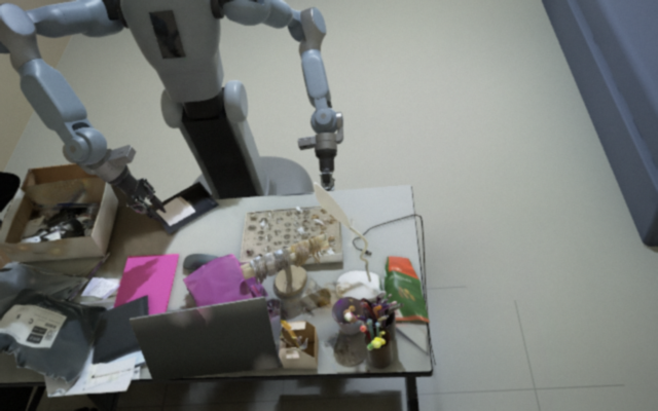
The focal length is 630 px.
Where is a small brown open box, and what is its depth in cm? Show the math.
Position in the image: (293, 356)
Opposite edges: (298, 320), (298, 368)
Apparent size = 368 − 320 = 48 px
Real size ≈ 12.1 cm
Depth = focal length × real size / apparent size = 630 × 12.1 / 48 = 158.8 cm
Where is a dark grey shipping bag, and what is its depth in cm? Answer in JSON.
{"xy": [52, 339], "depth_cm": 160.6}
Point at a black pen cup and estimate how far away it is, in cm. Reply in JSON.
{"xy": [384, 321], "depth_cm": 154.3}
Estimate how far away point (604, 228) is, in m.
2.626
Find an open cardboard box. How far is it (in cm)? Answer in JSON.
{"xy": [26, 201], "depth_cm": 199.5}
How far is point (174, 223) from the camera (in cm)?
190.6
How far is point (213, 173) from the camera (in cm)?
237.8
